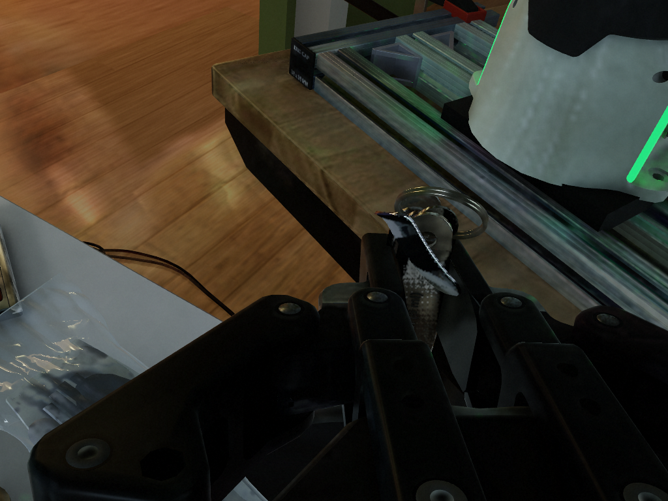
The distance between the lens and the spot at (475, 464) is 0.085 metres.
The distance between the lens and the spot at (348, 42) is 0.585 metres.
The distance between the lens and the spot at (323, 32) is 0.593 metres.
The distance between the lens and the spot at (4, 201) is 0.454 metres.
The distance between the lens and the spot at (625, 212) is 0.423 metres.
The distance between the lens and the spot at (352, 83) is 0.529 metres.
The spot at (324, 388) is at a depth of 0.120 metres.
